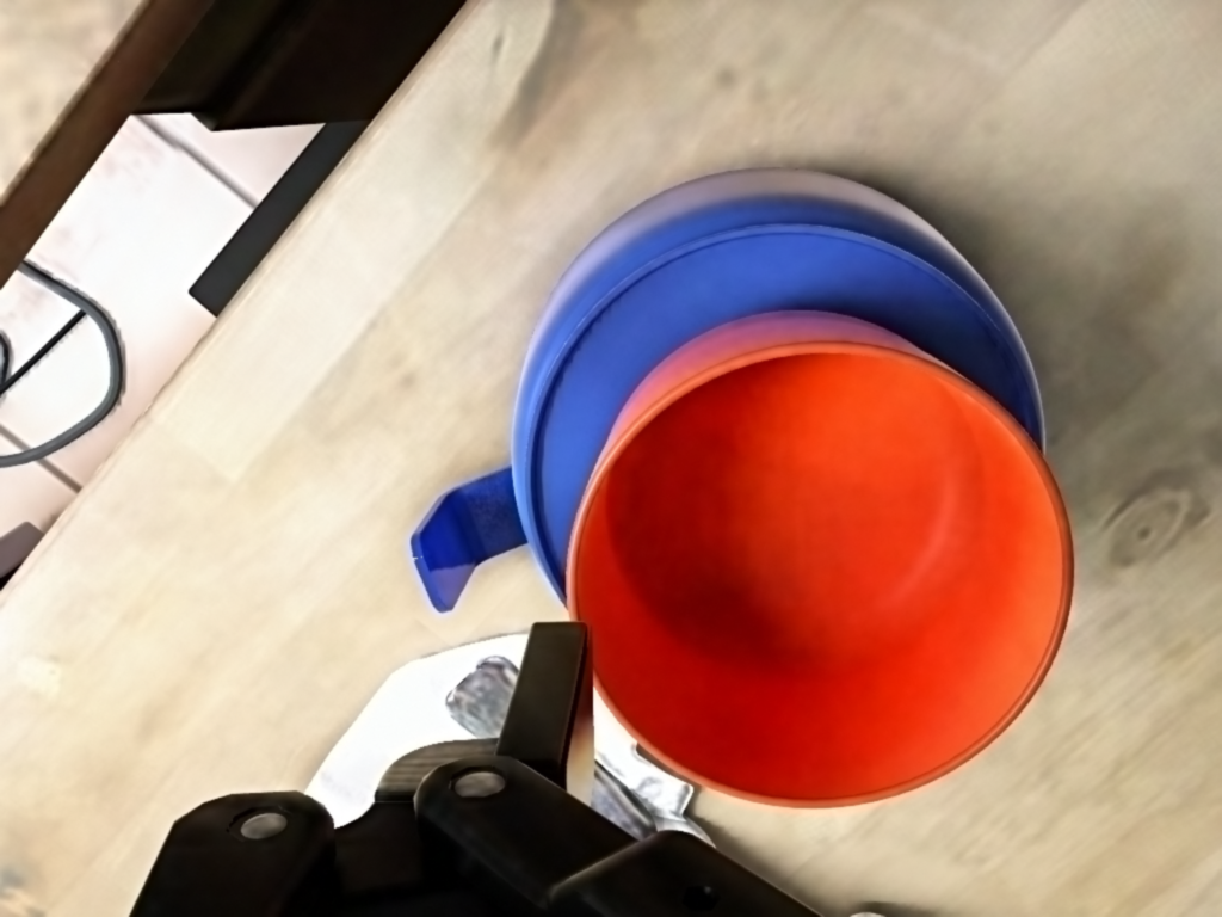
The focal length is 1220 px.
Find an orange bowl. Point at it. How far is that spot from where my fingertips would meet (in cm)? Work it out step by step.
Where the fingertips would meet: at (905, 647), depth ≈ 16.8 cm
Orange bowl: at (776, 576), depth ≈ 22.5 cm
Forward = object depth - fingertip depth = 22.5 - 16.8 = 5.7 cm
Right of the fingertips ≈ -1.0 cm
Down from the fingertips ≈ -0.4 cm
Total distance = √(forward² + right² + down²) = √(5.7² + (-1.0)² + (-0.4)²) = 5.8 cm
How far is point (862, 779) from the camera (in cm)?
19.2
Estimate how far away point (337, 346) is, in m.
0.269
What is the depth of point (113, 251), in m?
1.178
